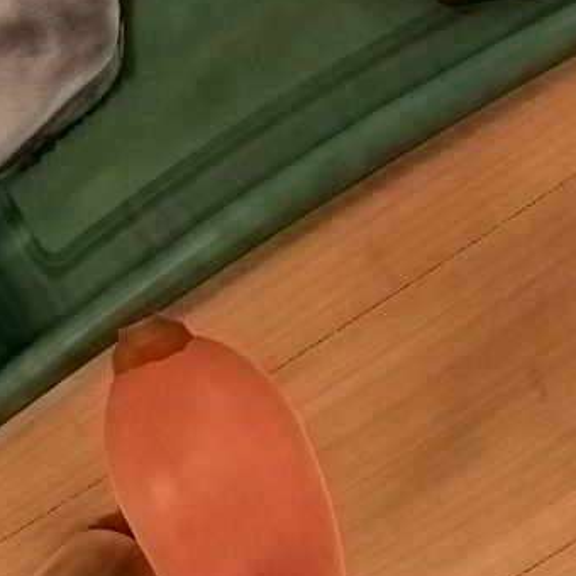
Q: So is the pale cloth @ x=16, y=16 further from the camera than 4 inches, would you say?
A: Yes
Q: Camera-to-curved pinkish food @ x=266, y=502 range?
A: About 2.2 inches
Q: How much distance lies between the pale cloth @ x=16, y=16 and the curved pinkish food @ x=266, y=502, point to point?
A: About 7.3 inches
